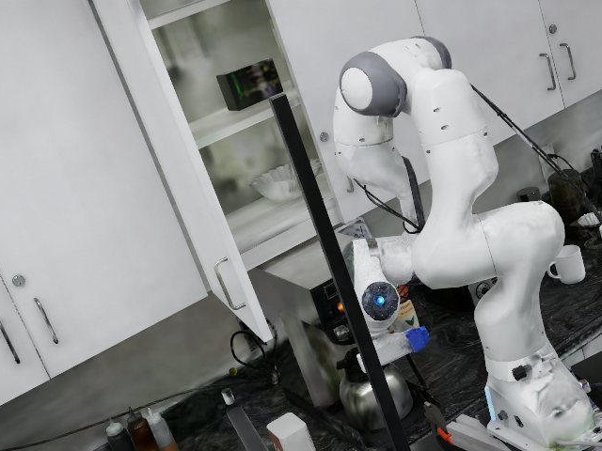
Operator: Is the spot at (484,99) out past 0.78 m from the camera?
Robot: Yes.
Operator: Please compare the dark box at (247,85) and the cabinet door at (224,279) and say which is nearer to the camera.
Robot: The cabinet door.
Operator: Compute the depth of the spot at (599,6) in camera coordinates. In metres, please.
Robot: 2.52 m.
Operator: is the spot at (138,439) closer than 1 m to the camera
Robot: No.
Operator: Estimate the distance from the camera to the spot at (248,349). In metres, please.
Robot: 2.47 m.
